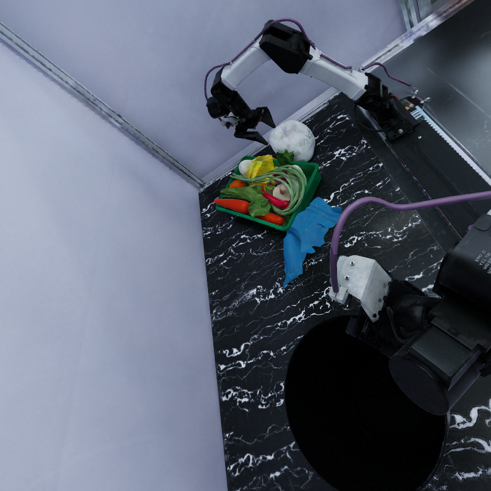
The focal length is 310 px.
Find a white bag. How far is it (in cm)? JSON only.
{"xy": [282, 136], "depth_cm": 103.6}
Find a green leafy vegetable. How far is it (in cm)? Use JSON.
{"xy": [247, 196], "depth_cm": 108.2}
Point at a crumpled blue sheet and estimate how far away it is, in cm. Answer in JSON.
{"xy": [312, 235], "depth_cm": 91.0}
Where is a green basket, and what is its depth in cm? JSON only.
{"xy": [310, 168], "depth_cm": 100.7}
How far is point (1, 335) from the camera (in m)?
0.537
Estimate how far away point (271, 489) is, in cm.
69.5
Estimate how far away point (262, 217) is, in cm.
102.3
